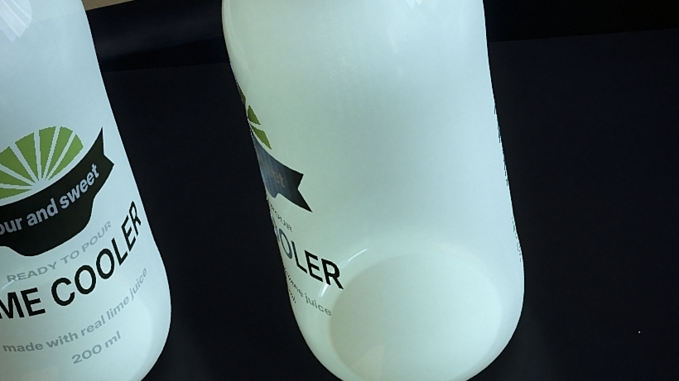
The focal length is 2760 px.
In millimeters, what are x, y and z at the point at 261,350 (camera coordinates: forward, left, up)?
(576, 16, -33)

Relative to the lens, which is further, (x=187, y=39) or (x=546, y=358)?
(x=187, y=39)

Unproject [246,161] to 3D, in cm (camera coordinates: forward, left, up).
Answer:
(61.2, 2.1, 0.6)

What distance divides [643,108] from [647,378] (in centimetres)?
7.4

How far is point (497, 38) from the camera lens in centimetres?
67.9

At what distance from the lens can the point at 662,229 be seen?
1.909 ft

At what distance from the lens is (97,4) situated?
5.661 ft

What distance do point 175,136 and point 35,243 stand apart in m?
0.099

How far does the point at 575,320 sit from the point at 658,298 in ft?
0.058

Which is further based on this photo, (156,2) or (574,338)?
(156,2)

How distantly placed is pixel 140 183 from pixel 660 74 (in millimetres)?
118

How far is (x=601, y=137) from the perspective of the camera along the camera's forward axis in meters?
0.601

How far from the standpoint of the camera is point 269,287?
0.587m

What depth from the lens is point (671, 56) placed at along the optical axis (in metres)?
0.614

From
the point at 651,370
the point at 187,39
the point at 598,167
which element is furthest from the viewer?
the point at 187,39

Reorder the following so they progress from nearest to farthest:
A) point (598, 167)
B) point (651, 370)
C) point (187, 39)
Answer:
point (651, 370) → point (598, 167) → point (187, 39)

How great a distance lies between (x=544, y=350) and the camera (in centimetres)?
56.5

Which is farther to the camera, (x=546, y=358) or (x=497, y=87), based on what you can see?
(x=497, y=87)

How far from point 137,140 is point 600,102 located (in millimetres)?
104

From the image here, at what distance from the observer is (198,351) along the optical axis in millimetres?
578

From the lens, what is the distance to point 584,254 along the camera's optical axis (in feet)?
1.904

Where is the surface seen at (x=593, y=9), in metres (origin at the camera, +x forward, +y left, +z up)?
(0.673, -0.062, 0.044)

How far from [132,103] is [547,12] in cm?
11.1
